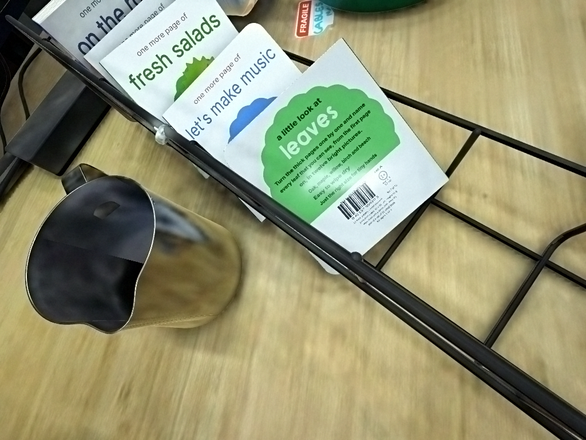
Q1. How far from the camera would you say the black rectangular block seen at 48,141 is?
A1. 246 millimetres

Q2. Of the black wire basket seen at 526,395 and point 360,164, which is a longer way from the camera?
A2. point 360,164

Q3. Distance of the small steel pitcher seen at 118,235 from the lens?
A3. 170 millimetres

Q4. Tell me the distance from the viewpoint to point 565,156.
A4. 165 millimetres

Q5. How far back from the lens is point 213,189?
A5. 218 millimetres

